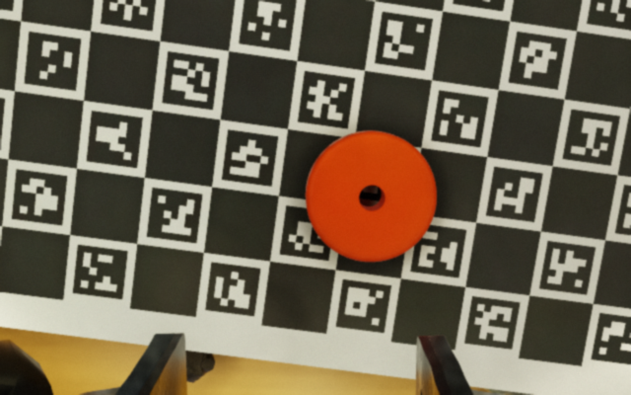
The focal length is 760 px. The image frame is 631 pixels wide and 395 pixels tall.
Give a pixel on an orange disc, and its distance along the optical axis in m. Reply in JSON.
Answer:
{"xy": [414, 198], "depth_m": 0.217}

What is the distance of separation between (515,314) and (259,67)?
108 millimetres

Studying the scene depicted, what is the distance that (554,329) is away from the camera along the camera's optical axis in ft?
0.77

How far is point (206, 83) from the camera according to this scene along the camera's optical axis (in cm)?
22.1

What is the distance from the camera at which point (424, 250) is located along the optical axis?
0.23 metres

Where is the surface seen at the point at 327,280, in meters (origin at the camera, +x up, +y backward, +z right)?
(-0.025, -0.229, 0.004)

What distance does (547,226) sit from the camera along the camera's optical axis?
0.752 ft

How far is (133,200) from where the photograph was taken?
0.23 meters

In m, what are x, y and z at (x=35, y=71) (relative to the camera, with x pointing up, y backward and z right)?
(0.036, -0.219, -0.081)

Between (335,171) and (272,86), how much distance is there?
0.103 feet

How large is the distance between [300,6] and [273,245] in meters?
0.07

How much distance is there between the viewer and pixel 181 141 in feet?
0.73

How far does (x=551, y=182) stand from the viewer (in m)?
0.23

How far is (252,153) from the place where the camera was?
22.4 cm
